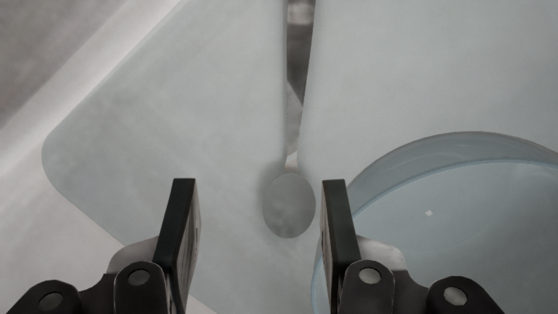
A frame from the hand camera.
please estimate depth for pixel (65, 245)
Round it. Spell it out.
Twenty-three centimetres
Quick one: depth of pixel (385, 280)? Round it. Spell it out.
Twelve centimetres
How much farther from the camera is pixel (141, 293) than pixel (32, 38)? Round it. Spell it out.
Three centimetres
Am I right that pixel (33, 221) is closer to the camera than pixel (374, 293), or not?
No
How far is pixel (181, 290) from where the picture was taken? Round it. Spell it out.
Thirteen centimetres
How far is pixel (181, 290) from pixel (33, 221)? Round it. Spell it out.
Twelve centimetres
